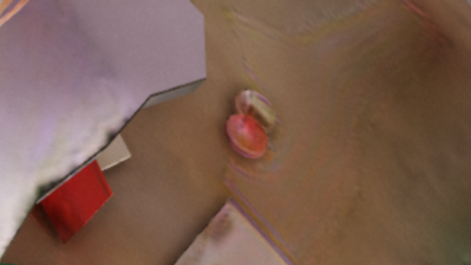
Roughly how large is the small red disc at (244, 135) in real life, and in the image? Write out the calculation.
Actual size ≈ 3.0 cm
Edge pixels: (227, 118), (263, 153)
Size in pixels = √((263 − 227)² + (153 − 118)²) = 50 px
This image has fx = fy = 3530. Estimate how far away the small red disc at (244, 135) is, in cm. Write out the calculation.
Depth = focal length × actual size / size in pixels = 3530 × 3.0 / 50 = 211.8 cm
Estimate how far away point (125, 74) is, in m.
1.62
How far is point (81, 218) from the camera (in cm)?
193.9
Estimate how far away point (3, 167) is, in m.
1.54
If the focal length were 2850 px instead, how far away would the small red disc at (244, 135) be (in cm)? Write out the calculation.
Depth = focal length × actual size / size in pixels = 2850 × 3.0 / 50 = 171.0 cm
